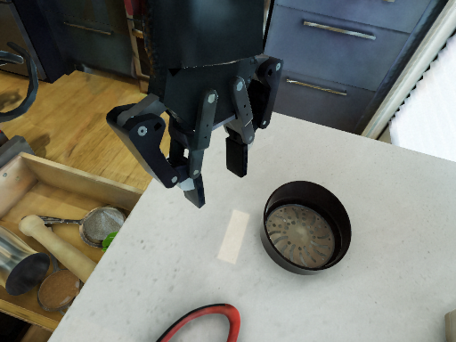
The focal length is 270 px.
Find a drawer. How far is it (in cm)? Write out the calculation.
Location: (337, 43)
Edge pixels: (267, 35), (392, 62)
Apparent size = sqrt((392 - 267)^2 + (62 - 35)^2) = 128 px
Real size ≈ 63.6 cm
Distance from the camera = focal length * real size / apparent size = 270 * 63.6 / 128 = 134.2 cm
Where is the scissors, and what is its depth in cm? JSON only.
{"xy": [226, 308], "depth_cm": 21.2}
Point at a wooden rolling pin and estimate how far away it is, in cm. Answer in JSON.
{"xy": [53, 242], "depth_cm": 51.8}
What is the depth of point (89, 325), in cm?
20.8
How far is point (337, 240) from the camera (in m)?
0.269
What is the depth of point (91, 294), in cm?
22.2
